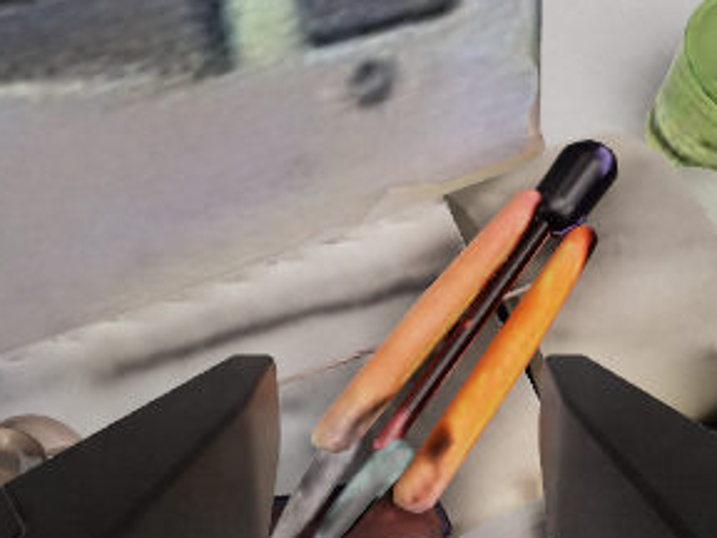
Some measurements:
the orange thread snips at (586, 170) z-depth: 194 mm
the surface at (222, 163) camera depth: 174 mm
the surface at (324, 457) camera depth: 176 mm
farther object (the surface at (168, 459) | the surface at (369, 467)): the surface at (369, 467)
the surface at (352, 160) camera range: 182 mm
